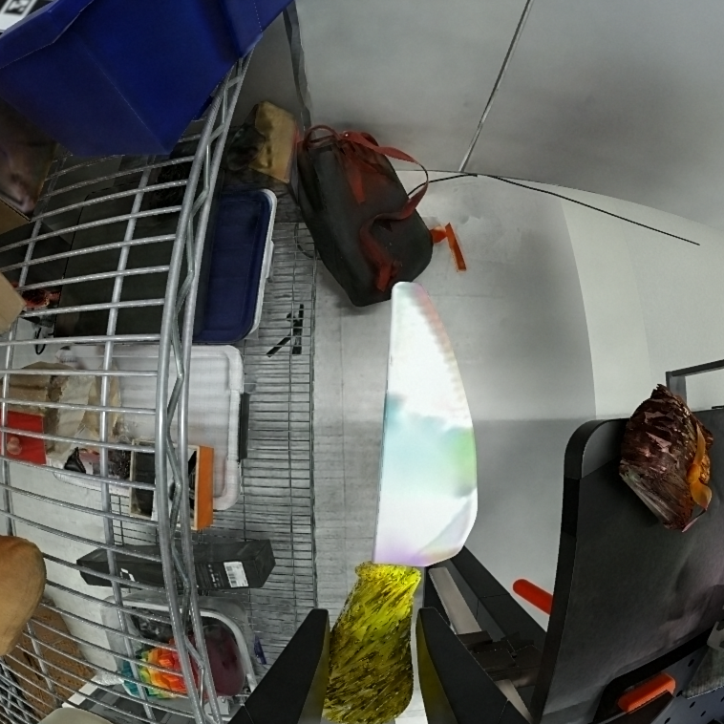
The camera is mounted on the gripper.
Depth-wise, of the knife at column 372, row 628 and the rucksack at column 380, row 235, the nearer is the knife.
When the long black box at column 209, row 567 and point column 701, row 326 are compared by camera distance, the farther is point column 701, row 326.
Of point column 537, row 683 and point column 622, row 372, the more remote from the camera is point column 622, row 372.
